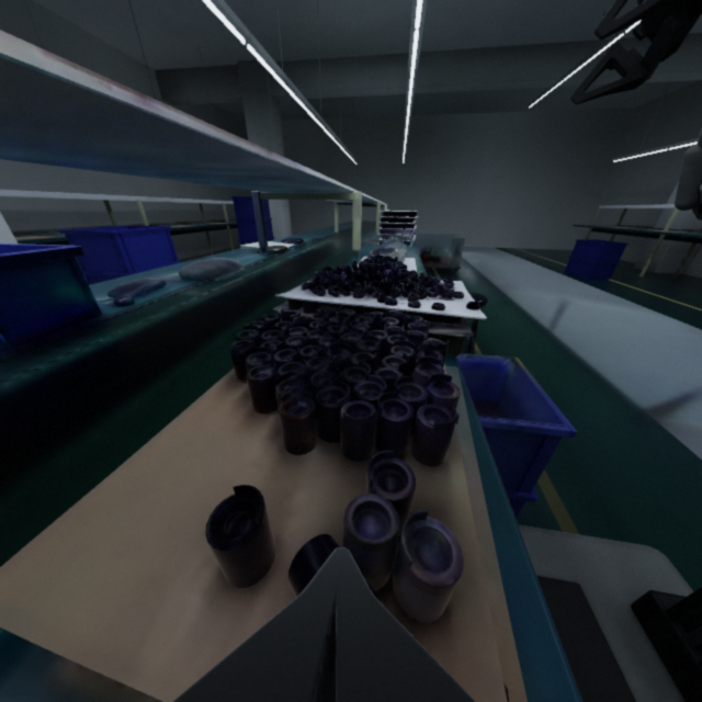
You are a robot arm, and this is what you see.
Question: To point directly at the dark purple cylinder at pixel (399,412), which way does the arm need to shift in the wrist camera view, upward or downward?
Answer: Move up in the image.

Question: To aim straight at pixel (255,630), how far up or down in the gripper's frame should the gripper travel? Answer in centimetres.
Answer: Go 7.2 cm down.

Question: In the gripper frame, what is the left/right and up/down move toward pixel (250,427)? Answer in centimetres.
Answer: That's 9.7 cm left and 0.3 cm up.

Question: In this wrist-cam shot, is pixel (177,533) on the left or the right side of the fingers?
Answer: Pretty sure it's left.

Question: Left of the end effector or right of it, where's the dark purple cylinder at pixel (399,412)?
Answer: Confirmed: right.

